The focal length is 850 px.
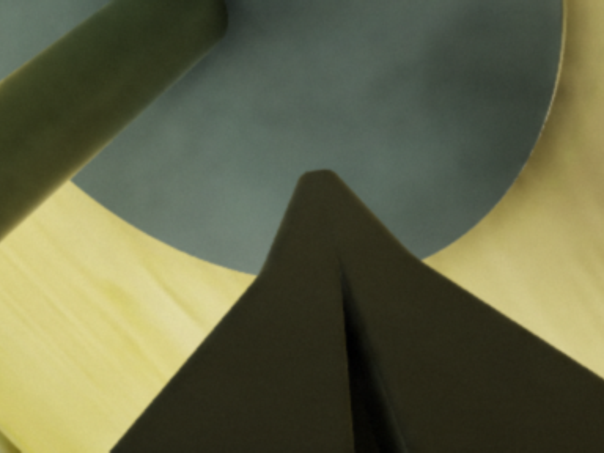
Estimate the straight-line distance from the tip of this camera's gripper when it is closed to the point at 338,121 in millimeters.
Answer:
51

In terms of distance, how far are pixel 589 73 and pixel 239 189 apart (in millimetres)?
80

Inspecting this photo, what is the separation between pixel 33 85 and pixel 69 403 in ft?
0.68

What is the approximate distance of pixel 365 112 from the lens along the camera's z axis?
0.533ft

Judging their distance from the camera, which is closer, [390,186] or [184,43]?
[184,43]

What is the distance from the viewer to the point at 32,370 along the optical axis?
307 mm

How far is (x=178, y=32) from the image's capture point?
15.0cm

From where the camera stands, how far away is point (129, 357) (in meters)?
0.27

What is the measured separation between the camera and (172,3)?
0.15 meters

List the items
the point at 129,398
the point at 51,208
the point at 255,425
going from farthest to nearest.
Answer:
1. the point at 129,398
2. the point at 51,208
3. the point at 255,425

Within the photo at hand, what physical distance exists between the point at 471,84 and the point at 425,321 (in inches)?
3.45

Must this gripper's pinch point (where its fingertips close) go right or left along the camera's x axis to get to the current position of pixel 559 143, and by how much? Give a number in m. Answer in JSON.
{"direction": "right", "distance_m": 0.043}

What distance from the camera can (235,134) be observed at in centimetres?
18.1

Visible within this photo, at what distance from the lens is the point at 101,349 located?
0.28 meters

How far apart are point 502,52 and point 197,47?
0.05m

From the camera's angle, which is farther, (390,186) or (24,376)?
(24,376)

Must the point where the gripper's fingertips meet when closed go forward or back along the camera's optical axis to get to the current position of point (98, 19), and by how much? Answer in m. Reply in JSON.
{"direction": "forward", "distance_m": 0.024}

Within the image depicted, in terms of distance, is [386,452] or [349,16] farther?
[349,16]

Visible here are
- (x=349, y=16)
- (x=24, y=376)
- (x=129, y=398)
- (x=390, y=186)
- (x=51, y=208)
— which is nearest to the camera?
(x=349, y=16)

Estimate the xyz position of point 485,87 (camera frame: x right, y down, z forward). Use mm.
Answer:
(32, -24, 148)

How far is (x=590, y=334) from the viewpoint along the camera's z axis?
0.18m

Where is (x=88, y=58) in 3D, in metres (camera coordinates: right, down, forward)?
(-0.034, -0.027, 0.135)

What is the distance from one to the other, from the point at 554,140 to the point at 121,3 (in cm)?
8.0

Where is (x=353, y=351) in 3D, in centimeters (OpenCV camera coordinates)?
(0.5, 1.2, 7.9)

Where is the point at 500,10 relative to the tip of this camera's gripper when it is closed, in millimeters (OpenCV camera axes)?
(29, -32, 18)

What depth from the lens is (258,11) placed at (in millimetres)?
158
